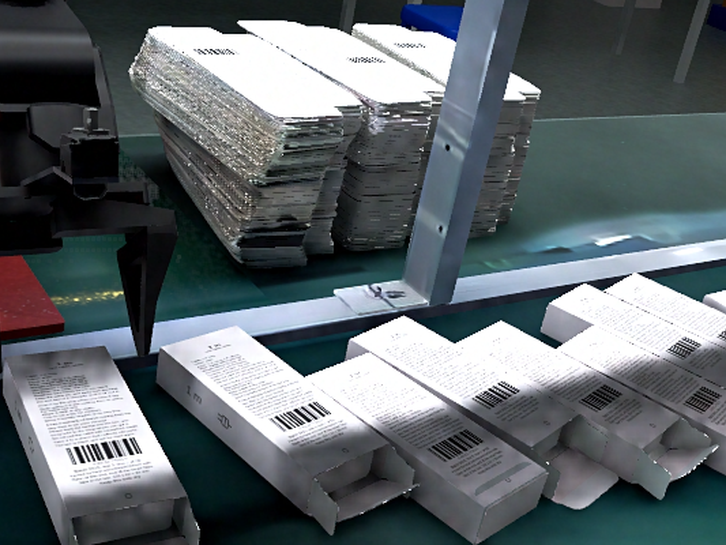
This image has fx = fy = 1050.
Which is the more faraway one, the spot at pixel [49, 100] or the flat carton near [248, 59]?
flat carton near [248, 59]
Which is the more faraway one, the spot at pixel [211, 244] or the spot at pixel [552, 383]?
spot at pixel [211, 244]
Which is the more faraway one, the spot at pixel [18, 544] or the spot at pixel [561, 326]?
spot at pixel [561, 326]
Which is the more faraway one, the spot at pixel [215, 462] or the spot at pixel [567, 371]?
spot at pixel [567, 371]
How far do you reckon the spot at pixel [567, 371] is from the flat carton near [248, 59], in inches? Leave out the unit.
15.0
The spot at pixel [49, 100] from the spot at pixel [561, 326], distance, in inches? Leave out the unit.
17.1
